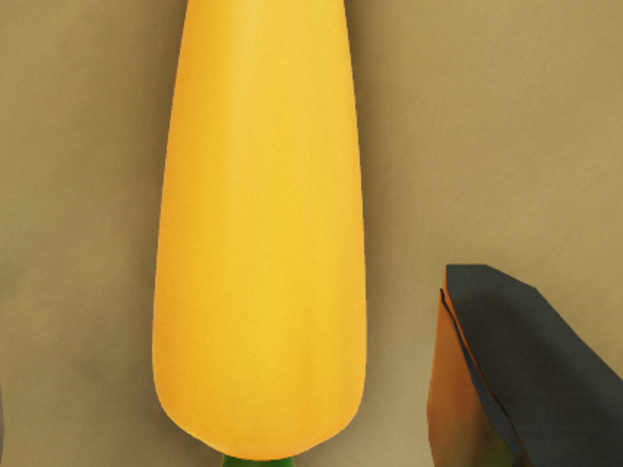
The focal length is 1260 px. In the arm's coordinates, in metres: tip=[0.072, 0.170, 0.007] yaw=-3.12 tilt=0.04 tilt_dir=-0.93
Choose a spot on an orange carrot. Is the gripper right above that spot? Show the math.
Orange carrot: pixel (237, 359)
Spot straight below the gripper: (215, 319)
Offset right in the image ≈ 0.003 m
Offset up in the image ≈ -0.005 m
Image right, in the arm's axes = (cos(yaw), sin(yaw)) = (cos(-3.12), sin(-3.12)) = (-1.000, -0.022)
Image up, in the arm's axes = (-sin(yaw), cos(yaw)) = (0.022, -1.000)
Move = offset right × image right + offset up × image up = 0.003 × (-1.000, -0.022) + (-0.005) × (0.022, -1.000) = (-0.003, 0.005) m
Goal = tip + move = (0.072, 0.170) + (-0.003, 0.005) = (0.069, 0.175) m
Length of the move = √((-0.003)² + 0.005²) = 0.006 m
Lined up (within 0.02 m)? 0.006 < 0.02, so yes
